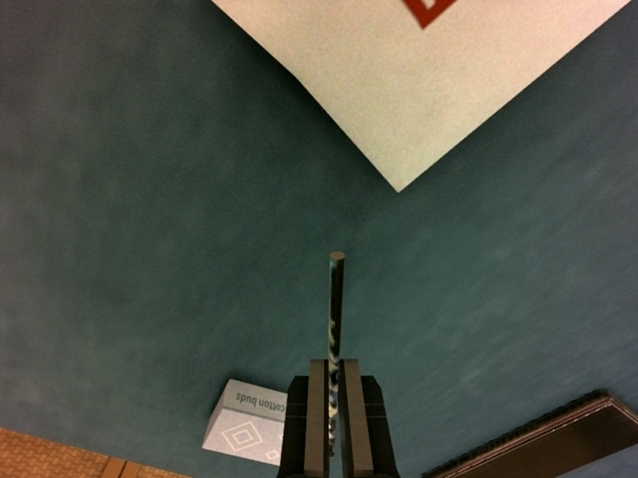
### Looking at this photo, what's the depth of the surface at 1,221?
roughly 160 millimeters

### Quick one: the surface at 314,310 nearer the lens than the surface at 257,171? Answer yes or no.
no

### Give the depth of the surface at 94,274 relative to the camera.
roughly 177 millimeters

### which of the surface at 500,157 and the surface at 405,295 does the camera see from farther away
the surface at 405,295

### I'd like the distance from the camera to the surface at 161,65.
roughly 126 millimeters

### What's the straight distance from the surface at 405,295 over to the surface at 1,221?
roughly 207 millimeters

